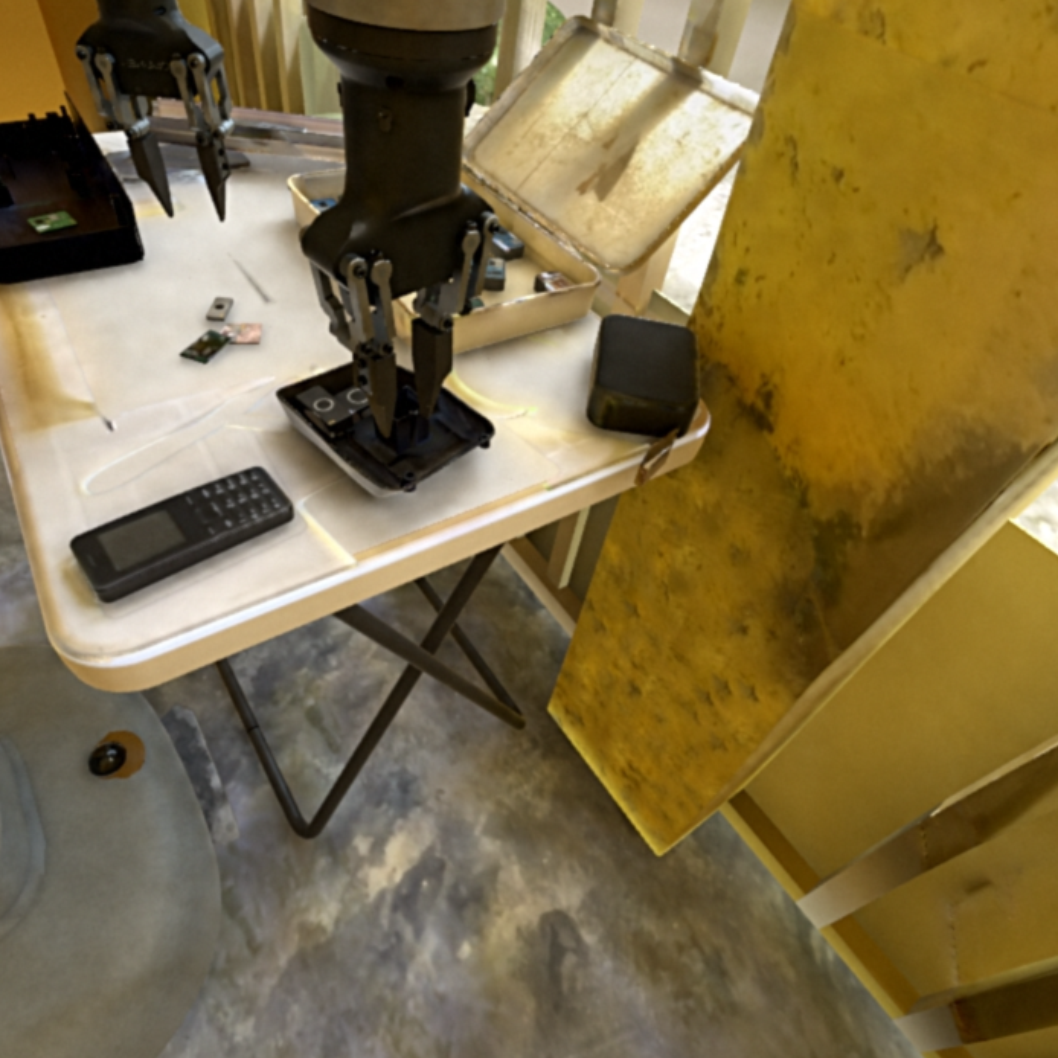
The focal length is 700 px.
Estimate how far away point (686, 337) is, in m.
0.582
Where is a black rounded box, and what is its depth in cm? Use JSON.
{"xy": [656, 368], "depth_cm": 54.7}
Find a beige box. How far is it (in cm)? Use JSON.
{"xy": [572, 154], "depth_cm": 71.7}
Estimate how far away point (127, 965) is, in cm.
70.1
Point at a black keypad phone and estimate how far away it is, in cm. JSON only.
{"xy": [171, 545], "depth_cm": 41.0}
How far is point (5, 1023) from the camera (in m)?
0.650
